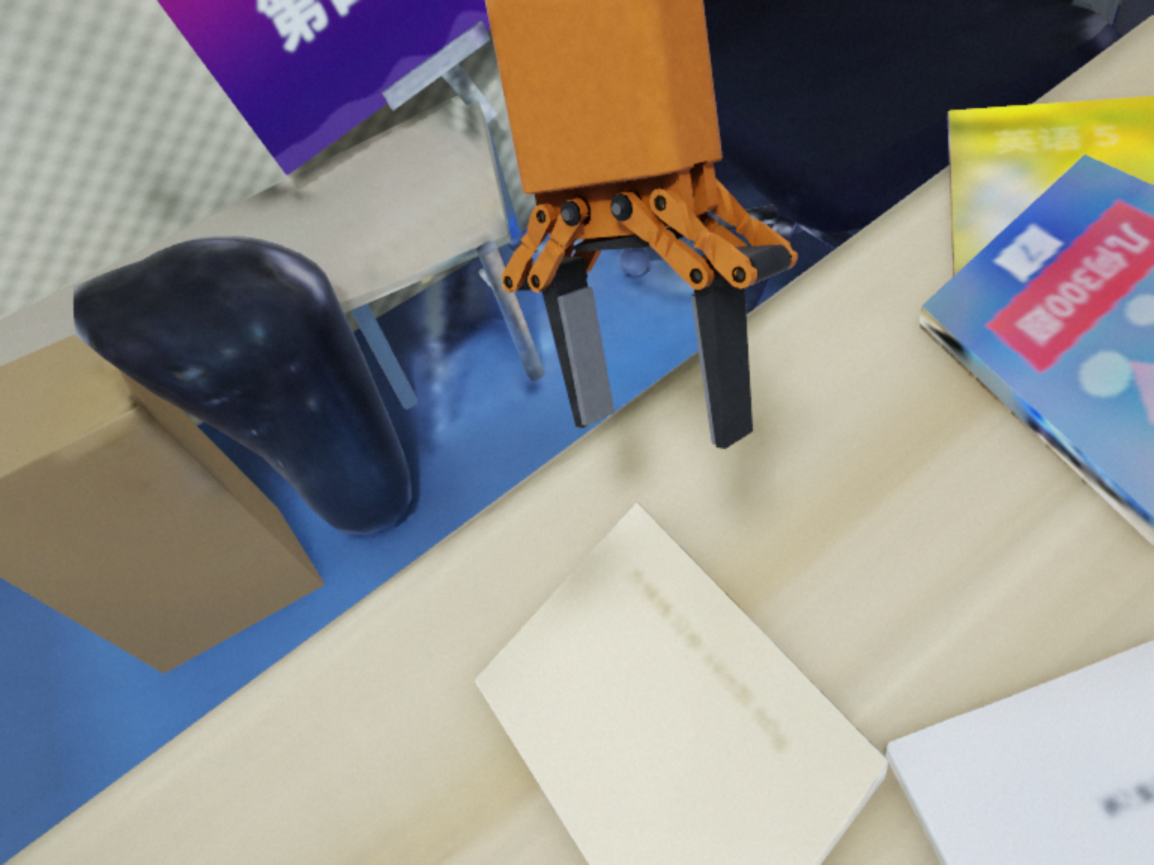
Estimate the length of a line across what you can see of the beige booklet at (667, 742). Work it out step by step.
Physical span ≈ 13.3 cm
Edge pixels: (571, 836), (772, 641)
Span in the image = √((772 − 571)² + (836 − 641)²) = 280 px
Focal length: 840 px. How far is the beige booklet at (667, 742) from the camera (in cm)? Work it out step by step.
Depth = focal length × physical span ÷ span in the image = 840 × 13.3 ÷ 280 = 39.9 cm
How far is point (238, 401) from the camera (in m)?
1.102
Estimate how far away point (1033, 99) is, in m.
1.027
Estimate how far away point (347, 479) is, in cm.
124.3
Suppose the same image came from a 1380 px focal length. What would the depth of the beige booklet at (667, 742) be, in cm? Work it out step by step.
Depth = focal length × physical span ÷ span in the image = 1380 × 13.3 ÷ 280 = 65.5 cm
